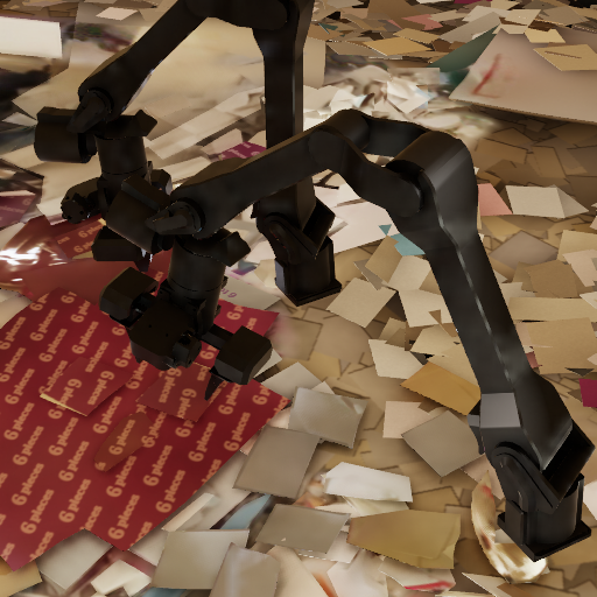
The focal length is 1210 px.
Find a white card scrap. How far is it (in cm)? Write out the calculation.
Position in the image: (379, 487)
Endpoints: (326, 476), (410, 488)
Span in pixels = sqrt((410 - 326)^2 + (488 - 476)^2) = 85 px
Physical span ≈ 9.2 cm
Distance from the camera = focal length * physical span / span in pixels = 1210 * 9.2 / 85 = 131.0 cm
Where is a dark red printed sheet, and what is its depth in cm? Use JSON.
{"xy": [48, 456], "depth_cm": 135.7}
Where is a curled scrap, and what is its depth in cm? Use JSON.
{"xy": [508, 564], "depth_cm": 119.3}
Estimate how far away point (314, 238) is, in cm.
144.2
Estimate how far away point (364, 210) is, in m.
1.730
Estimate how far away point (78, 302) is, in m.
1.558
